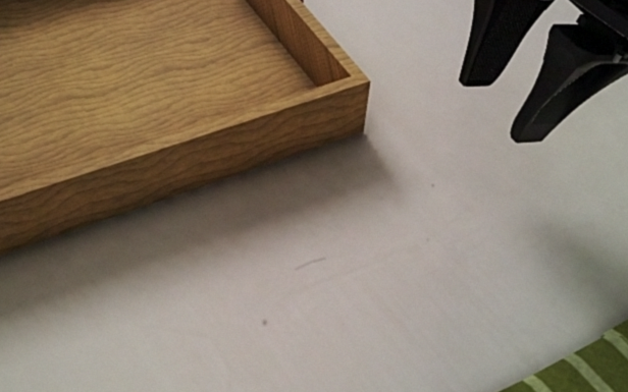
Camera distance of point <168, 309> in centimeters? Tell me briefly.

Looks like 63.0 centimetres.

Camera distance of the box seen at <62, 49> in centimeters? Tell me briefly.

Looks like 75.7 centimetres.

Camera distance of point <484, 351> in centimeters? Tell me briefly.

Looks like 62.7 centimetres.

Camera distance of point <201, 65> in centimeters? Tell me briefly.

Looks like 75.6 centimetres.

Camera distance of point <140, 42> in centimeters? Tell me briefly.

Looks like 76.7 centimetres.

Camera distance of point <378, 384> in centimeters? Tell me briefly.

Looks like 60.8 centimetres.

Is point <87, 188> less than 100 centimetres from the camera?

yes

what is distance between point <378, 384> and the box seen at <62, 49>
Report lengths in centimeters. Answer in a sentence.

It comes to 29.8 centimetres.

